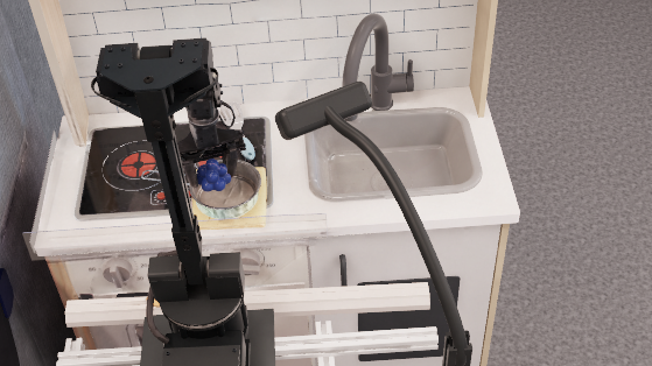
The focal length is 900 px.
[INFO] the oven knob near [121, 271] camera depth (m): 1.25
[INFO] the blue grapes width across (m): 0.04
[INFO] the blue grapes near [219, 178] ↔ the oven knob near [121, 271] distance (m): 0.20
